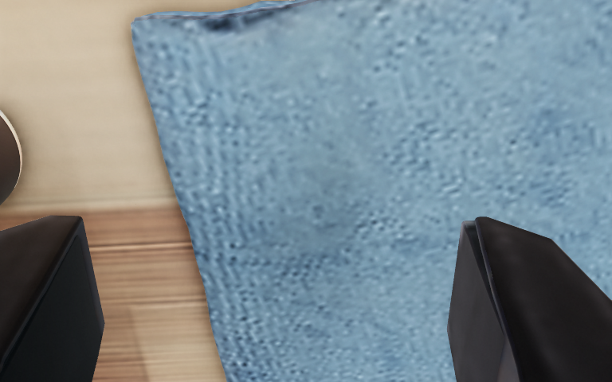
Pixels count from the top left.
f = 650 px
Tell me the distance from the viewpoint to the spot at (152, 66). Answer in centimeters. A rough figure will do. Number only.
=> 12
How far away does the spot at (291, 79) sit from the point where this was shot, in centimeters? A rough figure will do. Number only.
=> 12
Tell me the distance from the camera to the spot at (496, 130). Answer in centimeters. A rough figure will do. Number only.
=> 13
